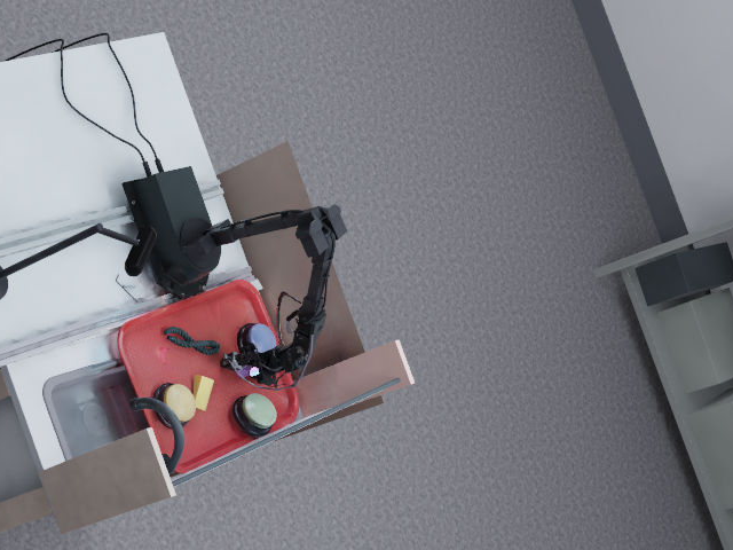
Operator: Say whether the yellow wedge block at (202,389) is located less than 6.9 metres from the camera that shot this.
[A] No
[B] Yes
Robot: B
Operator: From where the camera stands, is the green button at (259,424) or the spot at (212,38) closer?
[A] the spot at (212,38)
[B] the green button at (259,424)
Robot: B
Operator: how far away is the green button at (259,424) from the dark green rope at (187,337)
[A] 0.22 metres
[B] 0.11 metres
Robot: A
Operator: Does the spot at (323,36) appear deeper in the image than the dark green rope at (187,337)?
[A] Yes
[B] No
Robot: A
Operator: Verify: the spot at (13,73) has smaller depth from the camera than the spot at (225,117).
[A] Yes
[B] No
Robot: A
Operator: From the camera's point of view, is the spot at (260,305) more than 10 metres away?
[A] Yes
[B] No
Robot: B
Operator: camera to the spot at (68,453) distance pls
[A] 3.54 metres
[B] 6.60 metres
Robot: A
